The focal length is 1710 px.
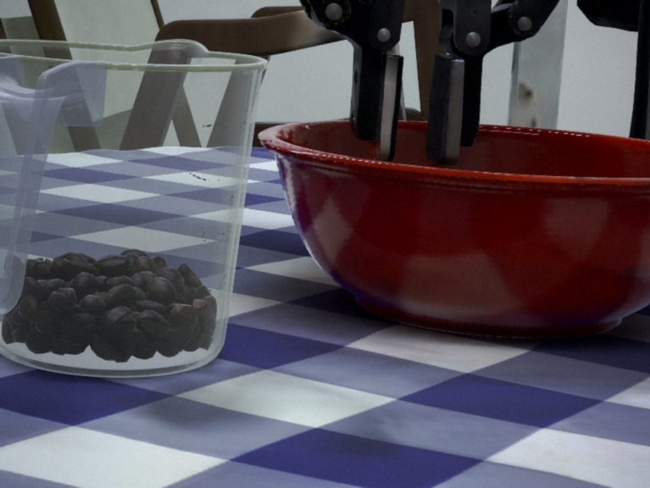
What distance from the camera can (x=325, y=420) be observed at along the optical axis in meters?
0.433

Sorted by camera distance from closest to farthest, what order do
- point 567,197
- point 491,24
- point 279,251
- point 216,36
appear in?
point 567,197 → point 491,24 → point 279,251 → point 216,36

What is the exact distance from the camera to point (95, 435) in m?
0.407

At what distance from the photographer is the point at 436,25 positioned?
2335mm

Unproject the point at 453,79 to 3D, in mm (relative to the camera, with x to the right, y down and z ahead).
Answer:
(44, -57, 588)

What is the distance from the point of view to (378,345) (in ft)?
1.707

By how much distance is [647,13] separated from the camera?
1546 mm

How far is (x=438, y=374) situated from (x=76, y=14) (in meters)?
1.699

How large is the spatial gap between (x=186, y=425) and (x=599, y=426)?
10.8 cm

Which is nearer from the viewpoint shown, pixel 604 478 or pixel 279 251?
pixel 604 478

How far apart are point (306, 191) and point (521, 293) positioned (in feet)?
0.250

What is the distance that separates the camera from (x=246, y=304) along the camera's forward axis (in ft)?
1.860

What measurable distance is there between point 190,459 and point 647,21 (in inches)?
48.23

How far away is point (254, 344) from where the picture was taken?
1.677ft

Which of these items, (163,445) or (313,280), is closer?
(163,445)

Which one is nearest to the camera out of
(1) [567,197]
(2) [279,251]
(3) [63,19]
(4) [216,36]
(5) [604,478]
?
(5) [604,478]

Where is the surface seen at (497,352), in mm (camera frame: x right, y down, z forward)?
(53, 33, 522)

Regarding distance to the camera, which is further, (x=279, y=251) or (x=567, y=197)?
(x=279, y=251)

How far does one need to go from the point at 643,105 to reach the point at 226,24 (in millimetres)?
517

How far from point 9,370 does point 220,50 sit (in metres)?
1.435

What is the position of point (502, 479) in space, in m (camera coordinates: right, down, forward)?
(0.041, 0.054, 0.393)

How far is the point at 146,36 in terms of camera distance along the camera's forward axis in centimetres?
233.0

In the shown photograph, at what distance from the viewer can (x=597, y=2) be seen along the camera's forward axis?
172.4 centimetres
